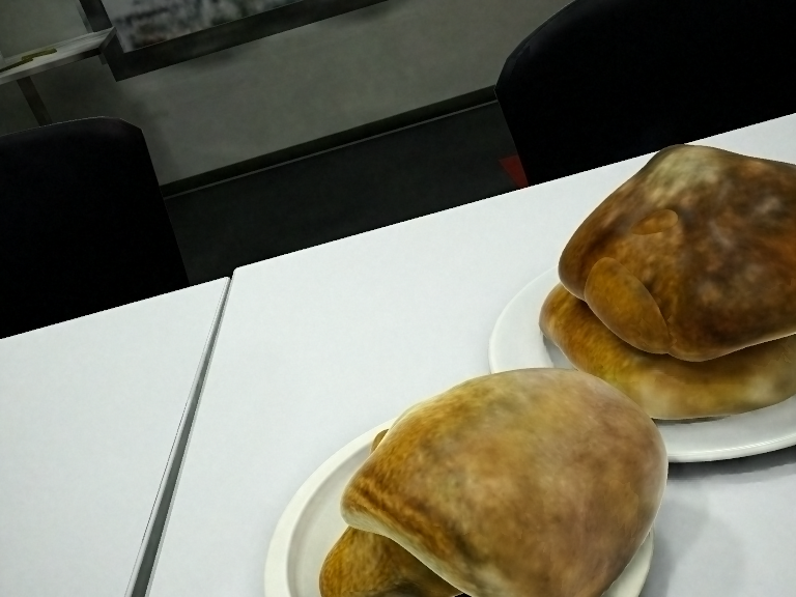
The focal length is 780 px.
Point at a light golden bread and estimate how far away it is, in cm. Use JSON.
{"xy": [544, 515], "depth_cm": 22.6}
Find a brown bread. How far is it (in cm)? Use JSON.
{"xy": [675, 276], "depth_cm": 30.3}
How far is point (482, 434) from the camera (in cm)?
23.6
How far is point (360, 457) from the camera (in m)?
0.35
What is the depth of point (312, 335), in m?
0.48
